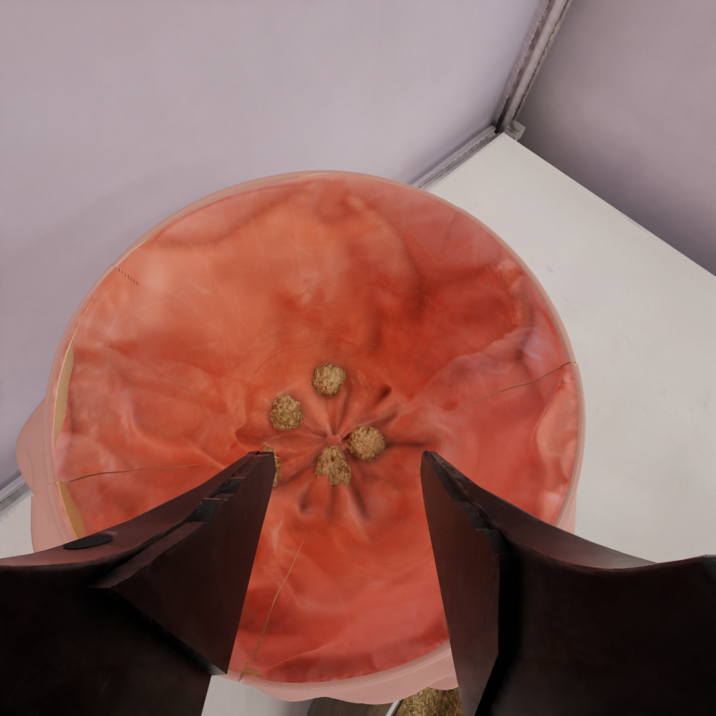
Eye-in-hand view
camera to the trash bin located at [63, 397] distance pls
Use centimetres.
16.1 centimetres

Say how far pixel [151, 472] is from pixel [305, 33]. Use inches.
12.8 inches

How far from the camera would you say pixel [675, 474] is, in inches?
15.9 inches

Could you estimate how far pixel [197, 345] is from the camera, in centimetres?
22.8 centimetres

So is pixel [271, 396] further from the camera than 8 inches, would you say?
yes

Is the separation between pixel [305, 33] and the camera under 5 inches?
no

